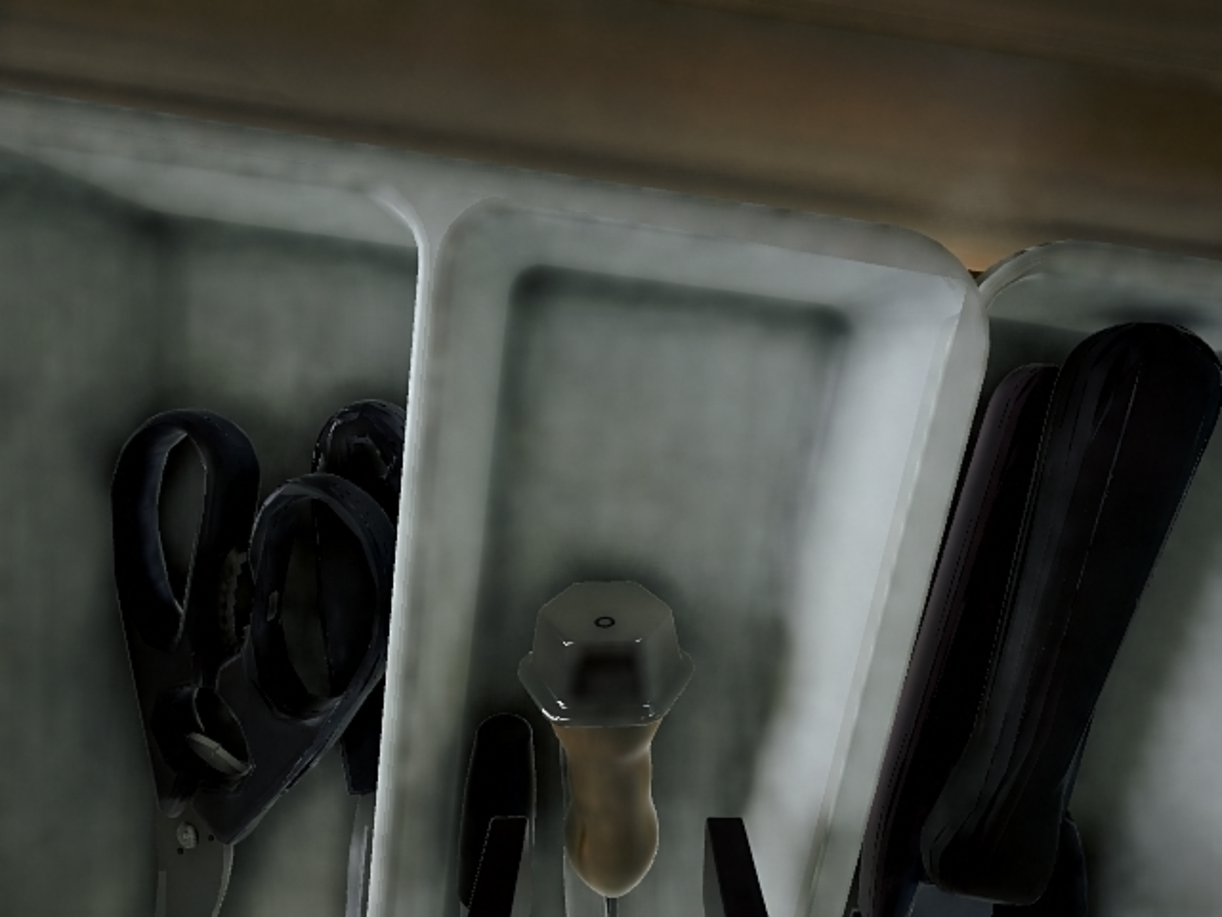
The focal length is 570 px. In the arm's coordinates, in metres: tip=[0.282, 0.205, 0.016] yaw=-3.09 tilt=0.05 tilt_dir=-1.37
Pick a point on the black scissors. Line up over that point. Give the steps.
Black scissors: at (228, 789)
Going straight down, the gripper lands at: (616, 776)
Offset right in the picture: about -0.101 m
Offset up in the picture: about -0.012 m
Picture right, in the arm's axes = (cos(yaw), sin(yaw)) = (cos(-3.09), sin(-3.09)) = (-0.999, -0.052)
Picture up, in the arm's axes = (-sin(yaw), cos(yaw)) = (0.052, -0.999)
Move = offset right * picture right + offset up * picture up = -0.101 * (-0.999, -0.052) + (-0.012) * (0.052, -0.999) = (0.100, 0.017) m
Goal = tip + move = (0.282, 0.205) + (0.100, 0.017) = (0.382, 0.222) m
Distance to move = sqrt(0.100^2 + 0.017^2) = 0.101 m
Already lined up (within 0.02 m)? 0.101 >= 0.02, so no
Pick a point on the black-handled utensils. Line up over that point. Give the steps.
Black-handled utensils: at (1032, 707)
Going straight down, the gripper lands at: (616, 776)
Offset right in the picture: about 0.094 m
Offset up in the picture: about 0.021 m
Picture right, in the arm's axes = (cos(yaw), sin(yaw)) = (cos(-3.09), sin(-3.09)) = (-0.999, -0.052)
Picture up, in the arm's axes = (-sin(yaw), cos(yaw)) = (0.052, -0.999)
Move = offset right * picture right + offset up * picture up = 0.094 * (-0.999, -0.052) + 0.021 * (0.052, -0.999) = (-0.093, -0.026) m
Goal = tip + move = (0.282, 0.205) + (-0.093, -0.026) = (0.189, 0.179) m
Distance to move = sqrt((-0.093)^2 + (-0.026)^2) = 0.097 m
Already lined up (within 0.02 m)? 0.097 >= 0.02, so no
